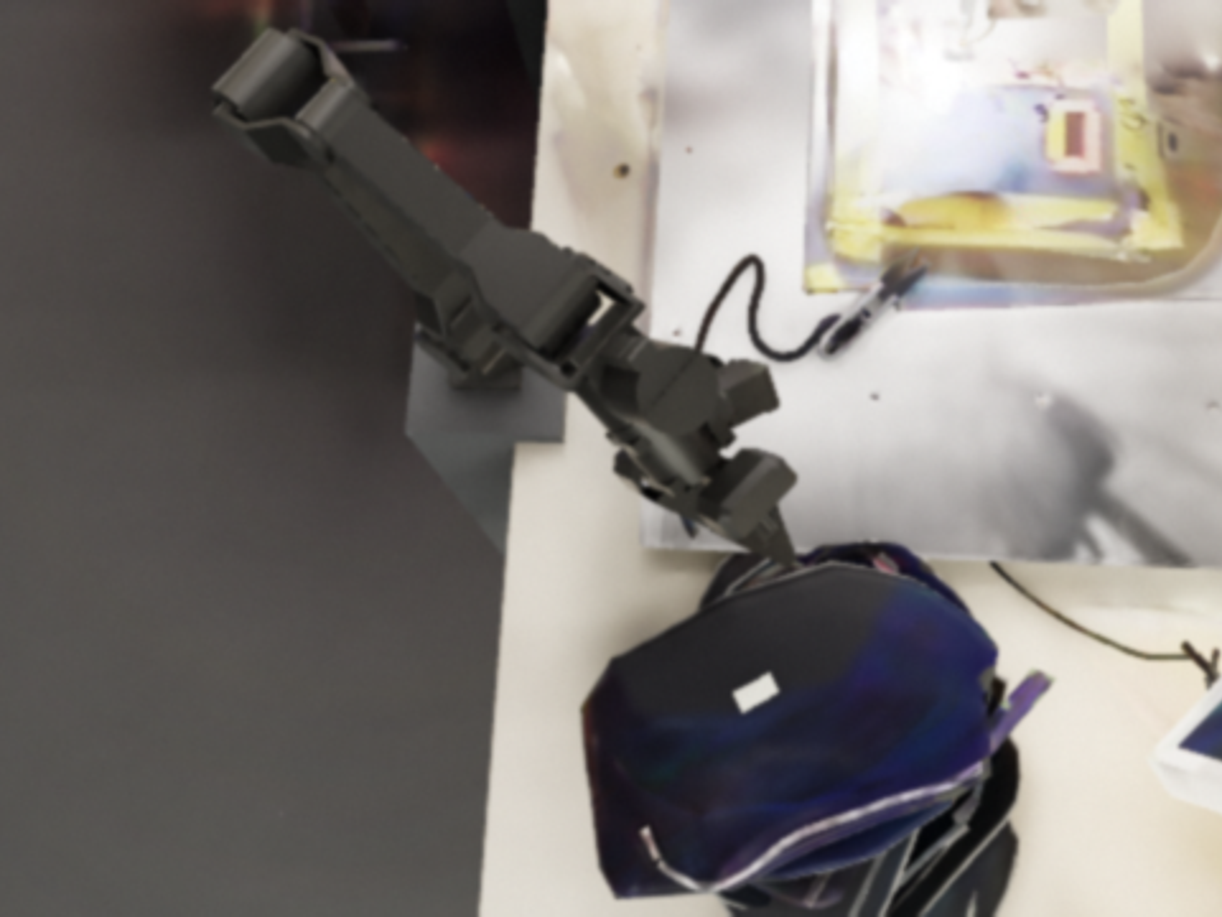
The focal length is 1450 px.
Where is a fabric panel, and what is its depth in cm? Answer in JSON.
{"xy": [892, 829], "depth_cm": 107.5}
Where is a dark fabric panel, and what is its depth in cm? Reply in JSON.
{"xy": [838, 880], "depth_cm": 108.3}
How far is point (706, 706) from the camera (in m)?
1.107
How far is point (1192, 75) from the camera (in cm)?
128.1
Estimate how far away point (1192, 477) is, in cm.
118.5
